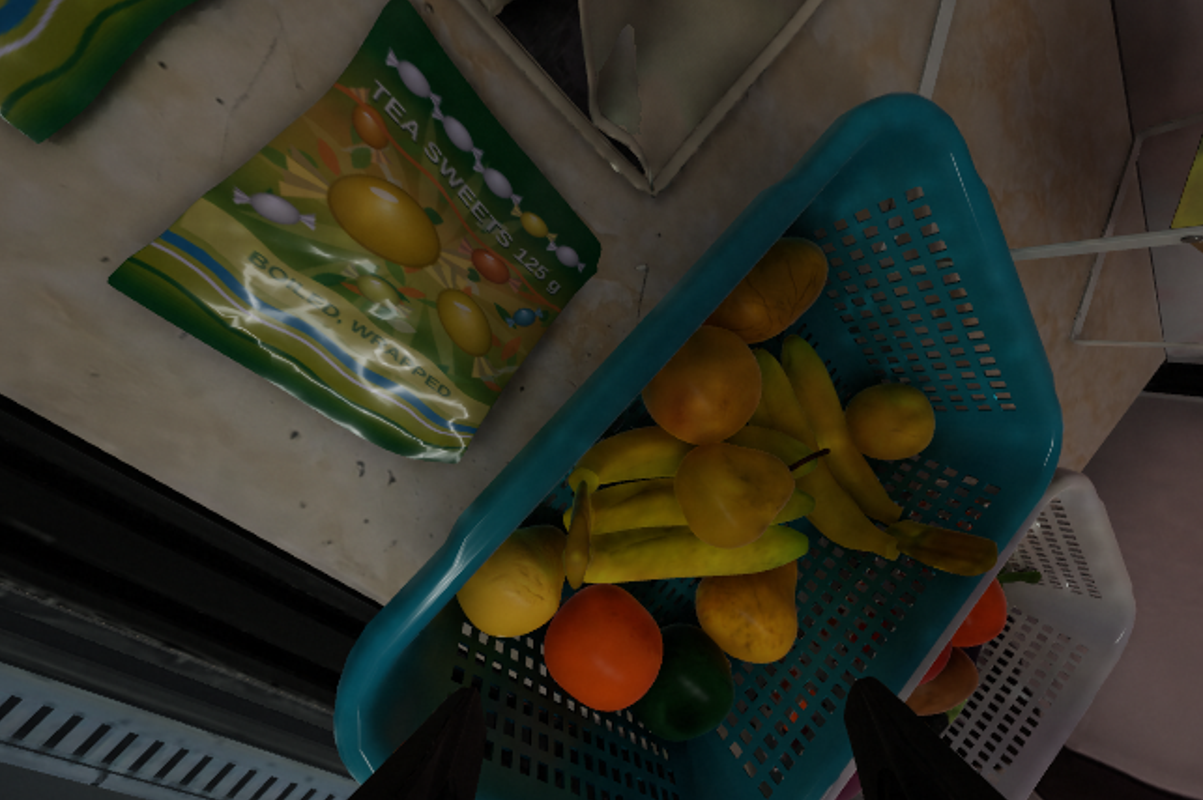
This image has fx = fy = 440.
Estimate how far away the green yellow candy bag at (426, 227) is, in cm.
19.7
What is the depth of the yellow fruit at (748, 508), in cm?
22.2
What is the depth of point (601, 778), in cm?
22.4
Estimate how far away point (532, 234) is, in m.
0.220
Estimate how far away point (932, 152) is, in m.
0.195
